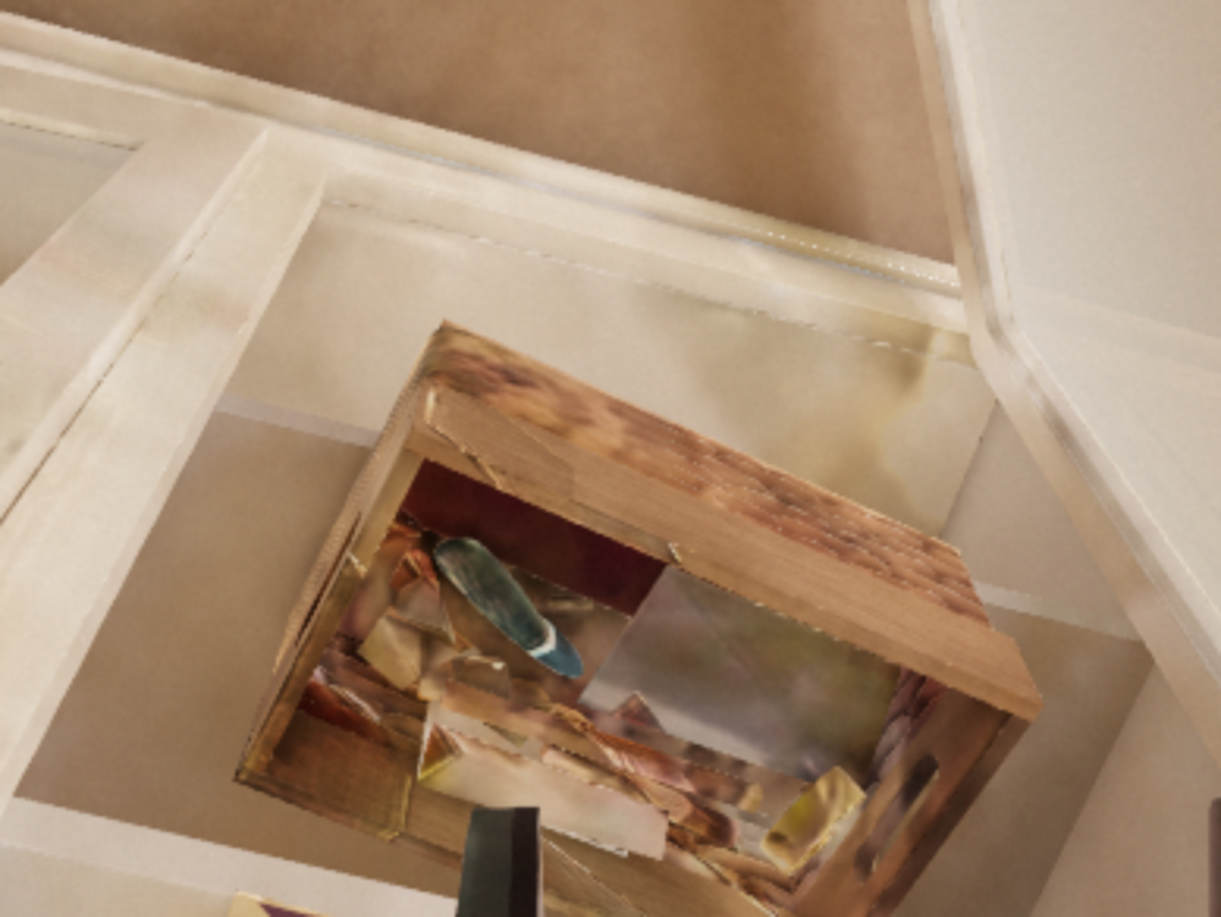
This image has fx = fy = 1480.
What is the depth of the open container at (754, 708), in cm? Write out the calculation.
True size ≈ 29.9 cm
Opposite edges: (326, 543), (953, 825)
Size in pixels = √((953 - 326)² + (825 - 543)²) = 687 px
Depth = focal length · true size / size in pixels = 1480 · 29.9 / 687 = 64.4 cm
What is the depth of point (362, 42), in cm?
106.2
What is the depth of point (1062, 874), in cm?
79.4
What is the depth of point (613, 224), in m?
1.05
